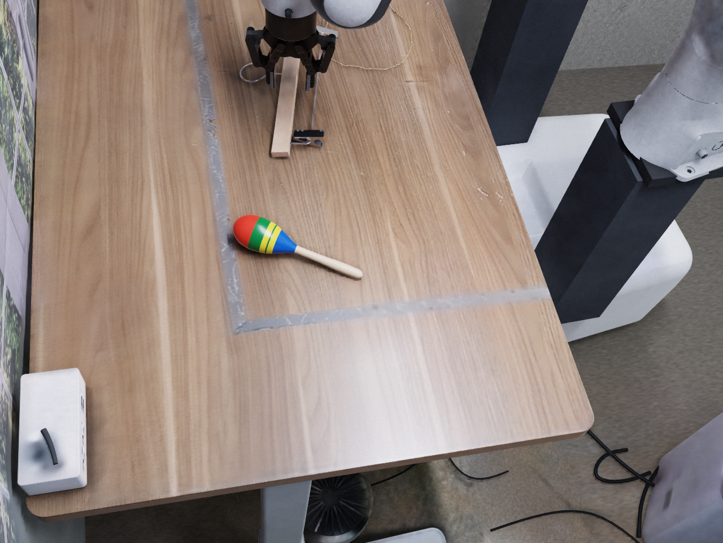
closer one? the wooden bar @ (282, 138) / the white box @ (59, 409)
That's the white box.

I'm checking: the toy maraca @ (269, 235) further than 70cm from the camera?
yes

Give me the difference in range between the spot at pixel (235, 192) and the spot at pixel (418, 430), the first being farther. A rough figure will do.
17cm behind.

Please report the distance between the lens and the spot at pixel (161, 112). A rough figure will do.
About 125cm.

